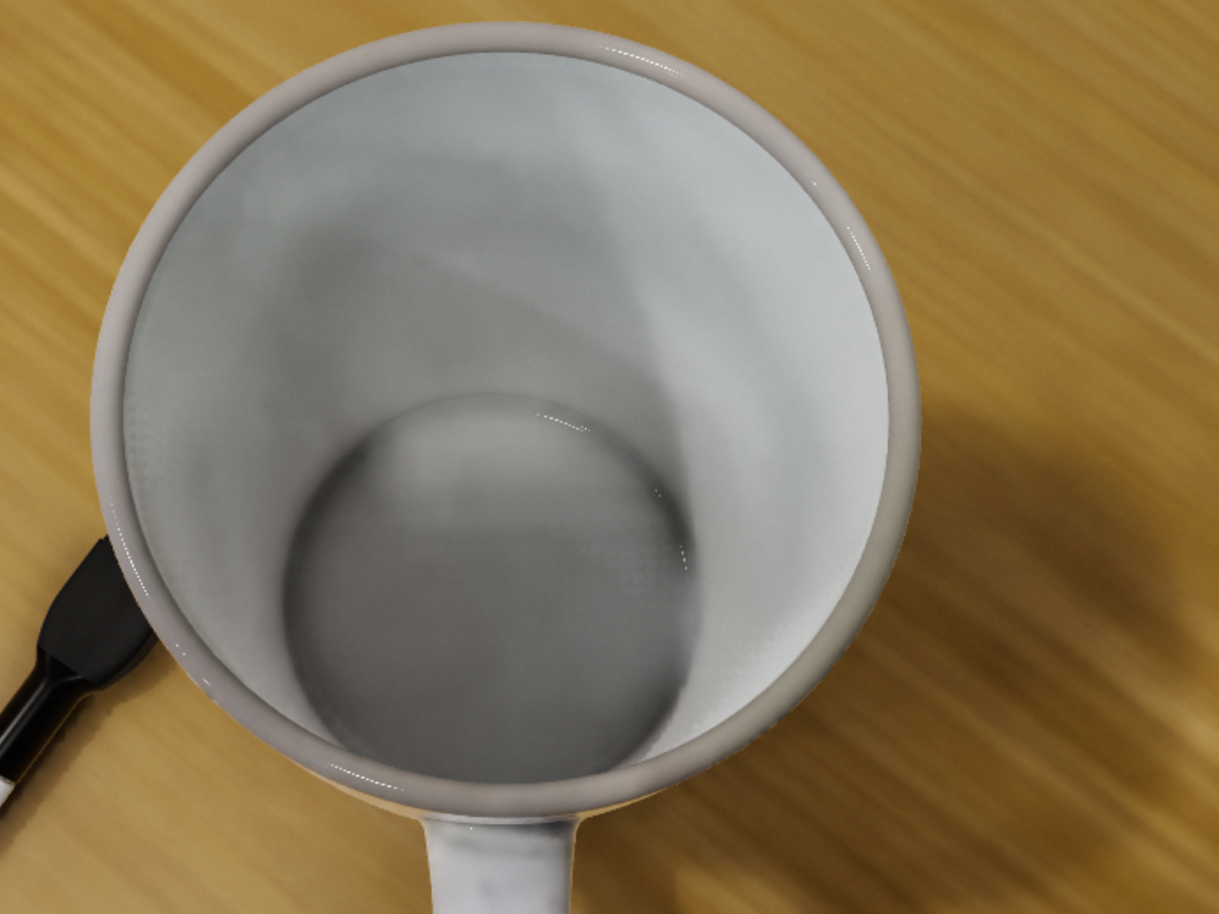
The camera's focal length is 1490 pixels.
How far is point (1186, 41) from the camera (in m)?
0.301
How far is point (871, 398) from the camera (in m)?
0.168
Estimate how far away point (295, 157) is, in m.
0.175
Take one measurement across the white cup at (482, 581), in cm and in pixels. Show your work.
Physical span ≈ 8.3 cm
Edge pixels: (233, 720), (913, 343)
Span in pixels = √((913 - 233)² + (720 - 343)²) = 778 px
